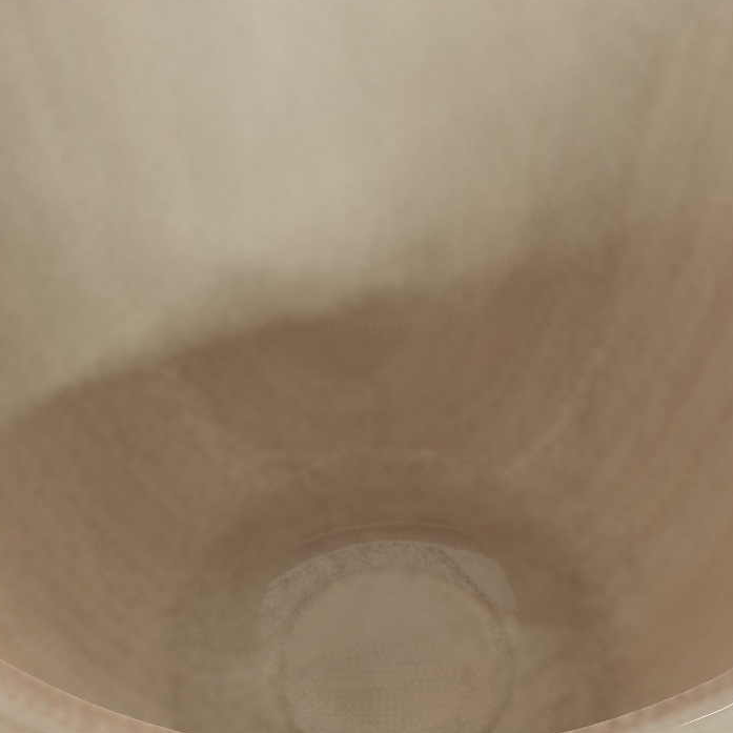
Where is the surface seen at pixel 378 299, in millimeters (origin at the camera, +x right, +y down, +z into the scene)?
(1, -8, 142)

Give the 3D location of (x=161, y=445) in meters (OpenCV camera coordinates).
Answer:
(-0.025, 0.010, 0.140)

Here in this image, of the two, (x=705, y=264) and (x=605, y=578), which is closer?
(x=705, y=264)

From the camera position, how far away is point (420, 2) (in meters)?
0.108

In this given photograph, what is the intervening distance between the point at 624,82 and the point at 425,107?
0.072 ft

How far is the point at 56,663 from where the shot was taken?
113 millimetres

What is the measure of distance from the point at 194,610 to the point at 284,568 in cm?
1.4

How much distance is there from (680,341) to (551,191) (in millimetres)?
21

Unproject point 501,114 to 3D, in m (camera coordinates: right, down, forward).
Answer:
(0.014, -0.026, 0.117)

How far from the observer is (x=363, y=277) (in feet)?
0.457

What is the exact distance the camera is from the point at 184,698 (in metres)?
0.144

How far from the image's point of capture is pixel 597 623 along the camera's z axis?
14.7 centimetres

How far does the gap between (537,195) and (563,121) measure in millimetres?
11

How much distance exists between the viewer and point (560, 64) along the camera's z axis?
109 millimetres

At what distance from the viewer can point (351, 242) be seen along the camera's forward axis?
135 millimetres

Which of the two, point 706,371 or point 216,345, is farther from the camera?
point 216,345

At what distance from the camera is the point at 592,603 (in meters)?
0.149

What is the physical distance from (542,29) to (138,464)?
6.9 cm

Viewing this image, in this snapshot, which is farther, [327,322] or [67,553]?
[327,322]

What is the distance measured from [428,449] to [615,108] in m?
0.064

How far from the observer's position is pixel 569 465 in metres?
0.148
